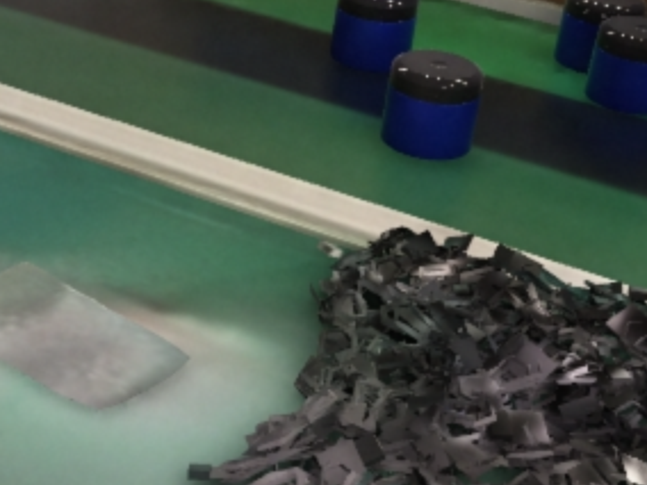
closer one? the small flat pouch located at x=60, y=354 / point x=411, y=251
the small flat pouch located at x=60, y=354
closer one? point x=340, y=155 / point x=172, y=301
point x=172, y=301
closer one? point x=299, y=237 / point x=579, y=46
point x=299, y=237
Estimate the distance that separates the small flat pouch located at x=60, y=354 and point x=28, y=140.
0.238 m
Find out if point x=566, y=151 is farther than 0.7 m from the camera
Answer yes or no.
yes
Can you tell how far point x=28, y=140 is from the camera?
0.823 m
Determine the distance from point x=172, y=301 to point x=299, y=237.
0.102 m
